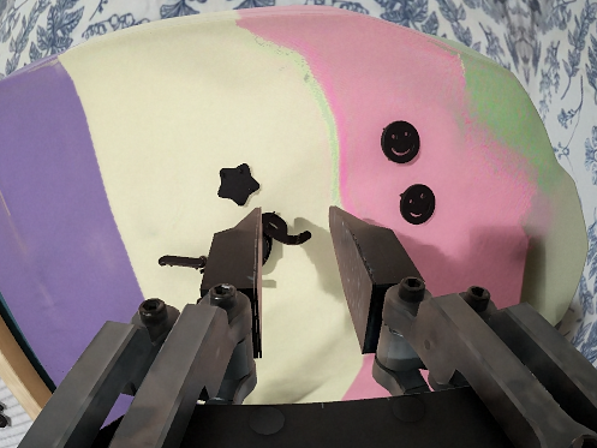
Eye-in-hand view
point (443, 219) depth from viewpoint: 17.7cm.
point (148, 317) depth from viewpoint: 6.1cm.
point (83, 166) depth from viewpoint: 14.7cm.
the black smiley at (424, 205) depth from viewpoint: 16.7cm.
